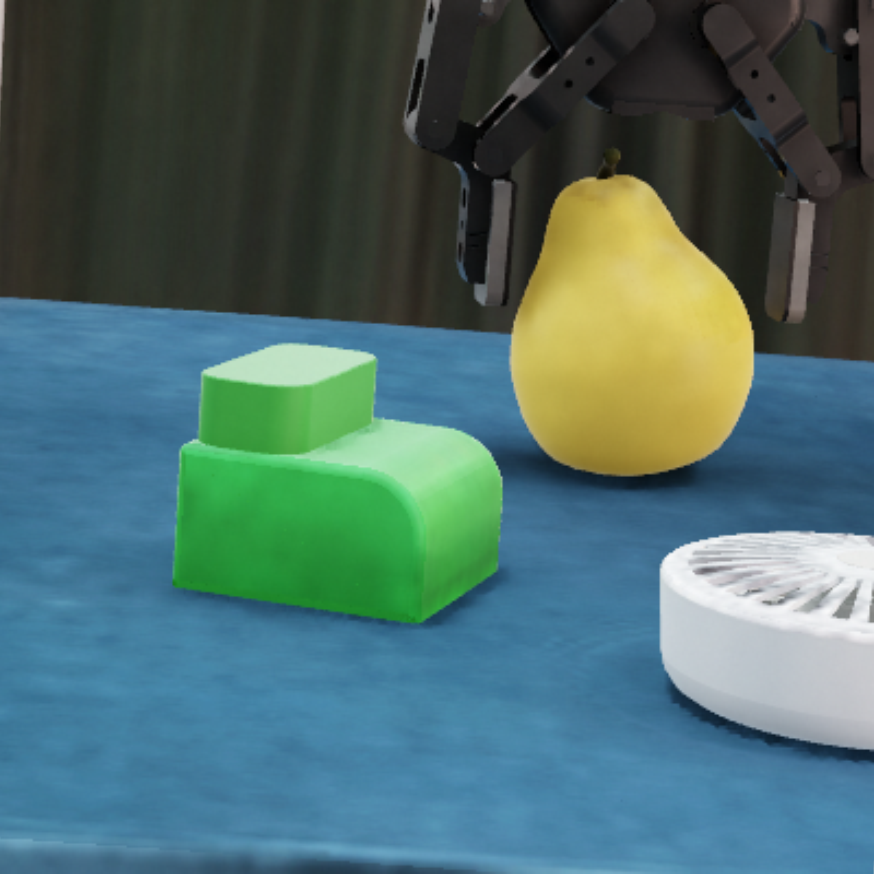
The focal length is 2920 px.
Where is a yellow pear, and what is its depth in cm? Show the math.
Pixel: (654, 322)
Edge pixels: (542, 252), (710, 453)
Apparent span = √((710 − 542)² + (453 − 252)²) = 262 px
Actual span ≈ 7.8 cm
Depth = focal length × actual span / apparent span = 2920 × 7.8 / 262 = 86.9 cm
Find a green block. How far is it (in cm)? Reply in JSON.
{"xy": [374, 494], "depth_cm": 68.3}
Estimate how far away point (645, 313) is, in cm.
85.1
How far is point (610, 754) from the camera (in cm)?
59.9
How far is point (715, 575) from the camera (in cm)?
63.6
